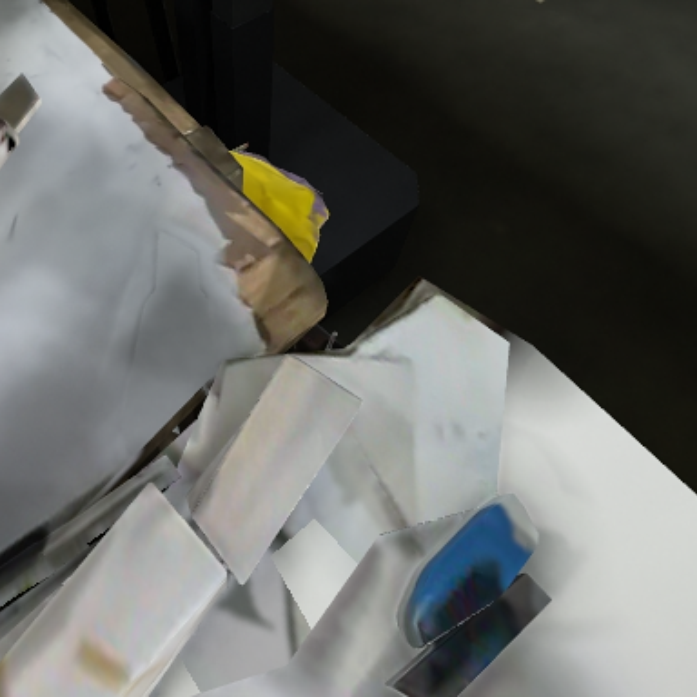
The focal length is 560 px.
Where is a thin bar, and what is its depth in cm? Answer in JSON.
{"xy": [13, 579], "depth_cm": 18.8}
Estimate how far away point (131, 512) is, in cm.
16.1
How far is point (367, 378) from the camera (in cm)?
23.3
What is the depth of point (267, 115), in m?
0.966
